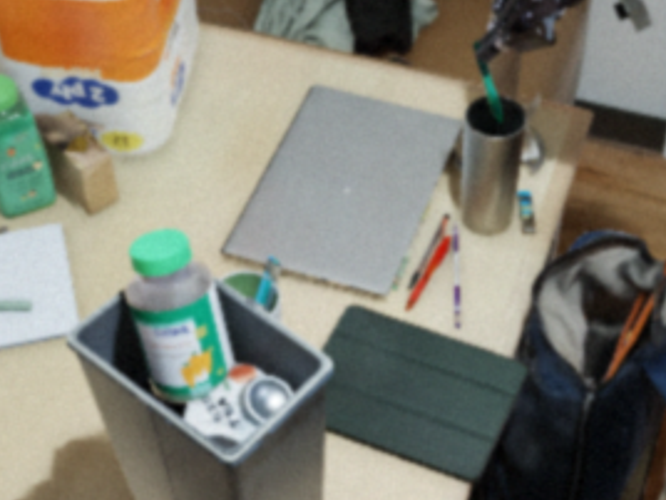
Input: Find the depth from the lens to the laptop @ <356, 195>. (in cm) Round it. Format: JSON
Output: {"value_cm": 202}
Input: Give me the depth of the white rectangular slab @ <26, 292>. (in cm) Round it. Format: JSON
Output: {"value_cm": 193}
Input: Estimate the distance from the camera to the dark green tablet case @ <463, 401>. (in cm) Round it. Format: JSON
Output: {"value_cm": 179}
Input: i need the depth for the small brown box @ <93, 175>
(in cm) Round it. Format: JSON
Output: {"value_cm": 198}
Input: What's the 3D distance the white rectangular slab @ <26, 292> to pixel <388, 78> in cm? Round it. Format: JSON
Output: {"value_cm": 63}
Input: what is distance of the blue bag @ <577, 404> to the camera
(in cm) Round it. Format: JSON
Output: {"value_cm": 177}
